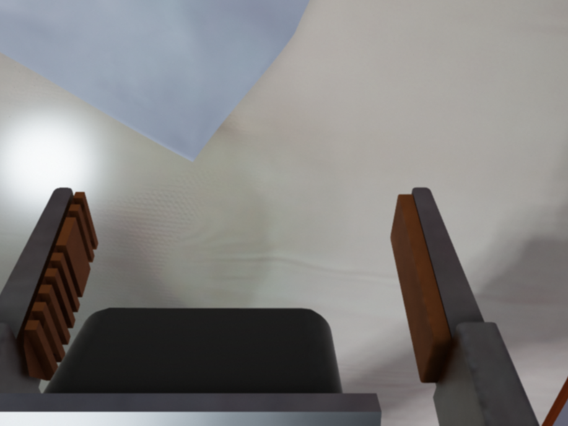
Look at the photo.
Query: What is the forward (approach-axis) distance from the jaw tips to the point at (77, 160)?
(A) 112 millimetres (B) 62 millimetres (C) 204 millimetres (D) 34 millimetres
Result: (C) 204 millimetres
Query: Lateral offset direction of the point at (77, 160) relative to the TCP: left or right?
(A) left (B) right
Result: (A) left
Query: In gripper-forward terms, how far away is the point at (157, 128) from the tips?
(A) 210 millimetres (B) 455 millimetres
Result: (A) 210 millimetres
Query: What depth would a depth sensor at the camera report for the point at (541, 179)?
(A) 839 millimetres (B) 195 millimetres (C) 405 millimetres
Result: (C) 405 millimetres
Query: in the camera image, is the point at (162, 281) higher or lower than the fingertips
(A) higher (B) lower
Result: (B) lower
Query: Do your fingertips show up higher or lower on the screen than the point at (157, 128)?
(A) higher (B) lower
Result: (B) lower
